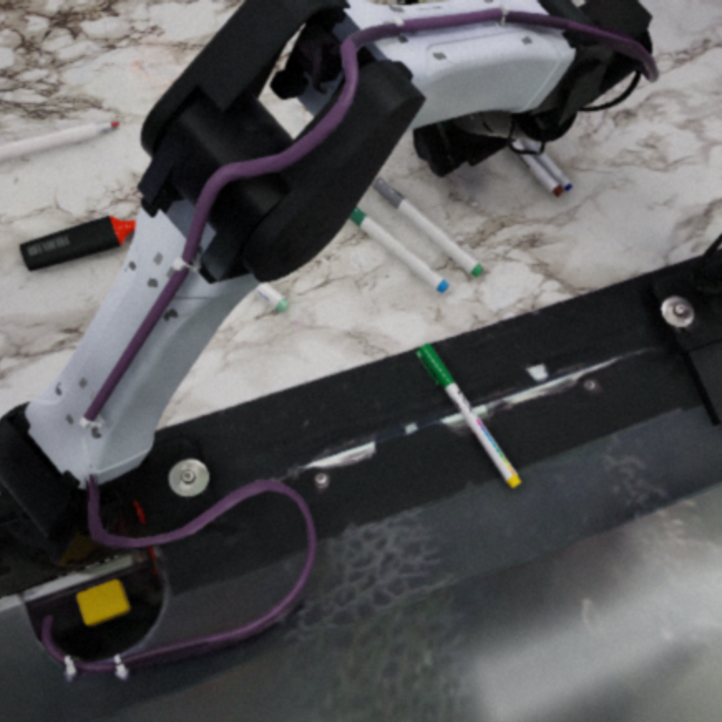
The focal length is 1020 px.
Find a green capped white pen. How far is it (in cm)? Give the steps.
Position in the image: (460, 405)
Opposite edges: (449, 384), (517, 486)
Apparent size = √((517 − 449)² + (486 − 384)²) = 123 px
Real size ≈ 10.2 cm
Depth = focal length × real size ÷ apparent size = 1020 × 10.2 ÷ 123 = 84.6 cm
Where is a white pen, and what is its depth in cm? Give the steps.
Position in the image: (462, 258)
Opposite edges: (400, 203), (480, 273)
Apparent size = √((480 − 400)² + (273 − 203)²) = 106 px
Real size ≈ 9.4 cm
Depth = focal length × real size ÷ apparent size = 1020 × 9.4 ÷ 106 = 90.5 cm
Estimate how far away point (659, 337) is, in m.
0.908
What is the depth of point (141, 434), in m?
0.626
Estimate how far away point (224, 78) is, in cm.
48.5
